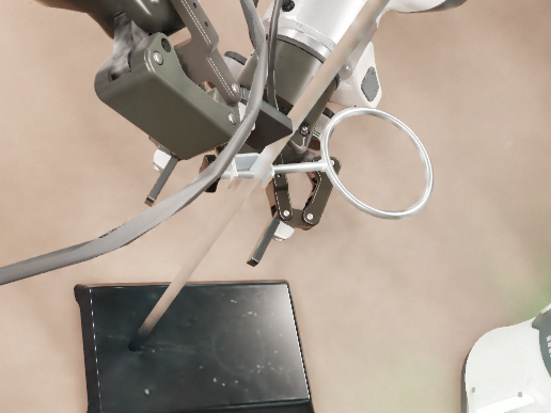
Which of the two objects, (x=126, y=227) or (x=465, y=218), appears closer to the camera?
(x=126, y=227)

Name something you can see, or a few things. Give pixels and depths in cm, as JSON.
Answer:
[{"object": "black rectangular slab", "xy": [238, 375], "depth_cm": 82.7}]

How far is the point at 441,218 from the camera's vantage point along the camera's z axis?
3.371 ft

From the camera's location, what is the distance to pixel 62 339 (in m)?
0.805

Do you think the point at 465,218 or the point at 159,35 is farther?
the point at 465,218

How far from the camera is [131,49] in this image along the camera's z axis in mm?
344

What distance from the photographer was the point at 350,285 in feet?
3.087

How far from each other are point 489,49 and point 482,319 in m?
0.394

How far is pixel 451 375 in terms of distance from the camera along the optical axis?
3.060 feet

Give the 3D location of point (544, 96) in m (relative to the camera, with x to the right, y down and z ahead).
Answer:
(0.347, -0.142, 1.190)

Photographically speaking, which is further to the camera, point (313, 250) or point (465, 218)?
point (465, 218)

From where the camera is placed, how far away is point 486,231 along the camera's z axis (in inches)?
41.04

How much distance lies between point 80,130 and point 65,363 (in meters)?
0.239

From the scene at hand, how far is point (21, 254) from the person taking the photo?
82.9 centimetres

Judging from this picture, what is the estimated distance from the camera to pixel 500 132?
3.700ft

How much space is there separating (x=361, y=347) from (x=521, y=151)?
36.8cm

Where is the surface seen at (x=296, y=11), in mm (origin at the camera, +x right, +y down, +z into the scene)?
(17, -155, 726)

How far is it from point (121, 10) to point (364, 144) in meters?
0.704
